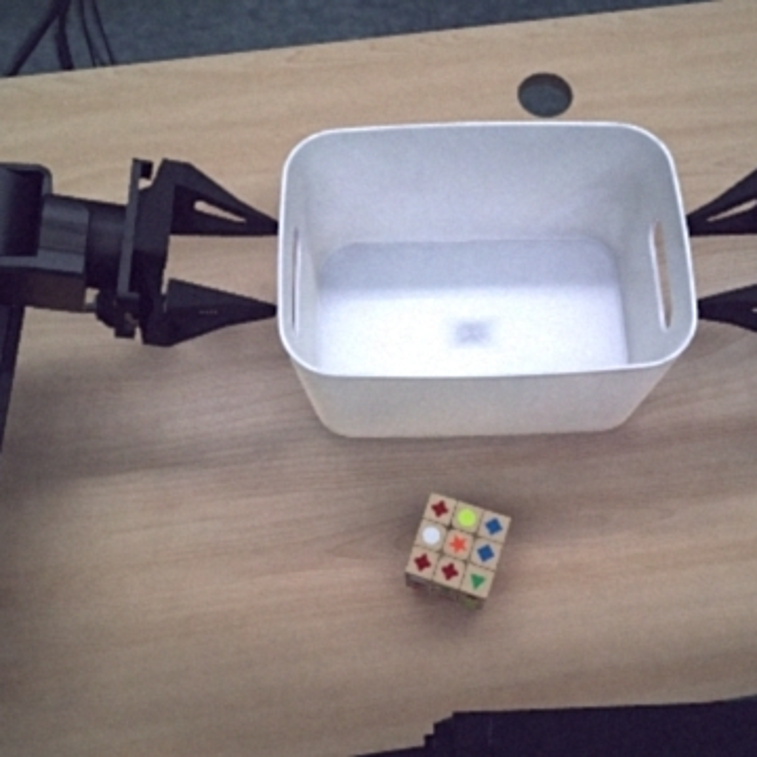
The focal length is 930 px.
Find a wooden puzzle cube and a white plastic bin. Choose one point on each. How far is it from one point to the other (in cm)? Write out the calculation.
Wooden puzzle cube: at (451, 554), depth ≈ 61.2 cm
White plastic bin: at (564, 303), depth ≈ 73.6 cm
Gap in the image plane ≈ 19.9 cm
Depth gap = 73.6 - 61.2 = 12.4 cm
Straight-line distance = √(gap in the image plane² + depth gap²) = √(19.9² + 12.4²) = 23.4 cm
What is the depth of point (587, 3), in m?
1.714
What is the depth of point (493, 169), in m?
0.673
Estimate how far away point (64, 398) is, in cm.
71.2
